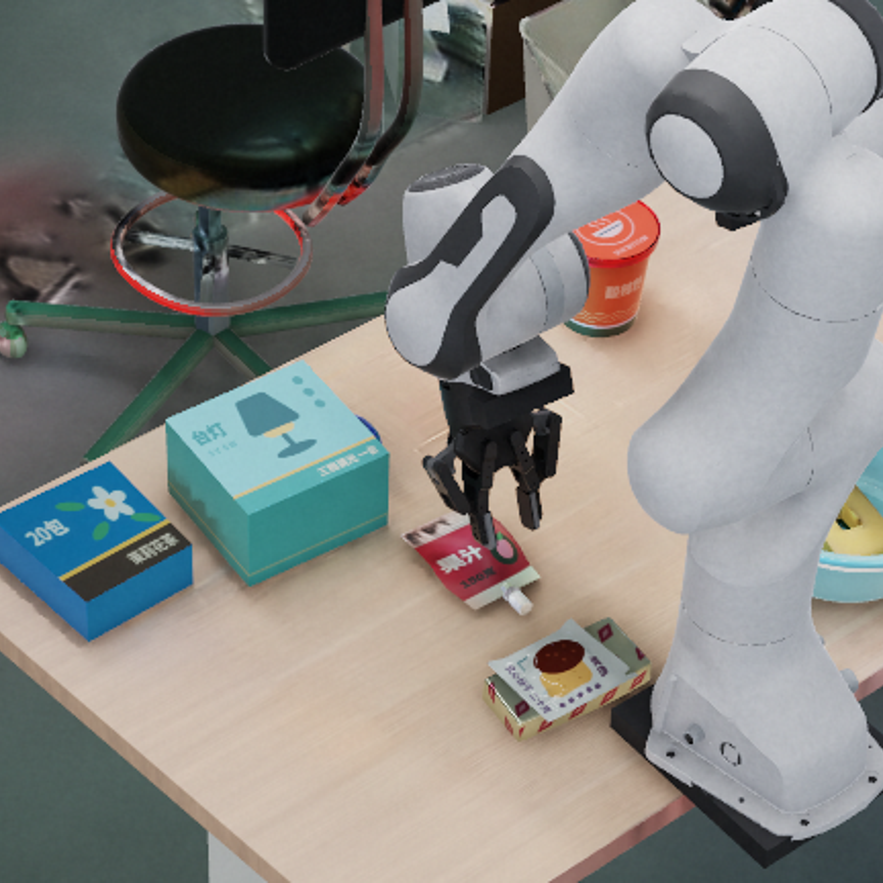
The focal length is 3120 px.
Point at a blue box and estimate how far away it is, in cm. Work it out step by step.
Position in the image: (113, 532)
Endpoints: (27, 586), (161, 511)
Size in pixels = sqrt((161 - 27)^2 + (586 - 511)^2) = 154 px
Actual size ≈ 13.4 cm
Depth = focal length * actual size / size in pixels = 3120 * 13.4 / 154 = 271.5 cm
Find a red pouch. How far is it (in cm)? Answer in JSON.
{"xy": [483, 581], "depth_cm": 283.8}
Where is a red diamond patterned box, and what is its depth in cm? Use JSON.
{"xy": [503, 698], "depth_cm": 271.9}
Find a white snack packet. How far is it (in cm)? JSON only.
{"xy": [577, 661], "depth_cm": 274.6}
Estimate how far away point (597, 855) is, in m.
2.639
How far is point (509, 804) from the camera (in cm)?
266.3
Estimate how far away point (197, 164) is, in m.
3.540
